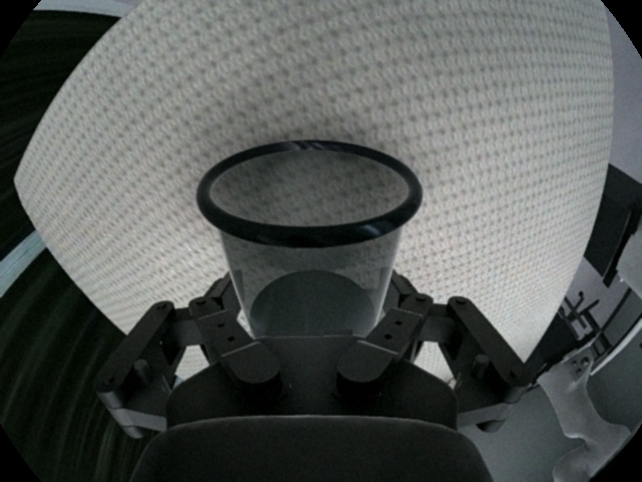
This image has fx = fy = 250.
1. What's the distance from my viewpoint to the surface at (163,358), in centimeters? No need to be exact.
8 centimeters.
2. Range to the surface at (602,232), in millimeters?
238 millimeters.
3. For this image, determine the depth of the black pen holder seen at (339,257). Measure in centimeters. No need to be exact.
8 centimeters.
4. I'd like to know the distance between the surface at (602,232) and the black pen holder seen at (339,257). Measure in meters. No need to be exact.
0.50 meters.
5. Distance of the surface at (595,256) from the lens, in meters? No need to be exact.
0.26 meters.
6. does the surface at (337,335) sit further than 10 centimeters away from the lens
No.
